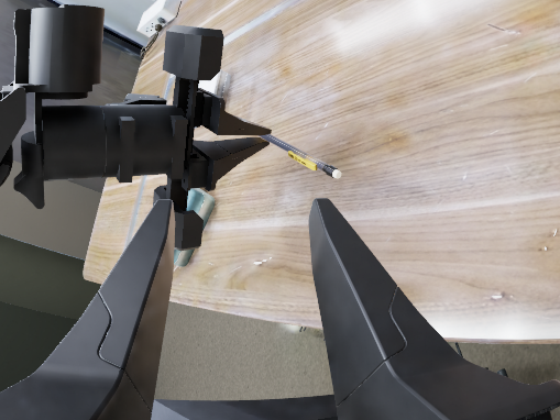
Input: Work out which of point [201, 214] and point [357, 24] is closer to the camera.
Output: Looks like point [357, 24].
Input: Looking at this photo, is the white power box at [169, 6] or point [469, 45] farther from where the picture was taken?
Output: The white power box at [169, 6] sits farther back.
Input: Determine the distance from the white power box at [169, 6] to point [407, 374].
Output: They're about 1037 millimetres apart.
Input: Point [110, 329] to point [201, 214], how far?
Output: It's about 504 millimetres.
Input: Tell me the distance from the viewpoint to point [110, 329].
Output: Somewhere near 73 millimetres.
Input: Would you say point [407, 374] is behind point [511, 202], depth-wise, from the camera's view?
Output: nope
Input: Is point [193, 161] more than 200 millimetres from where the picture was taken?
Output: yep
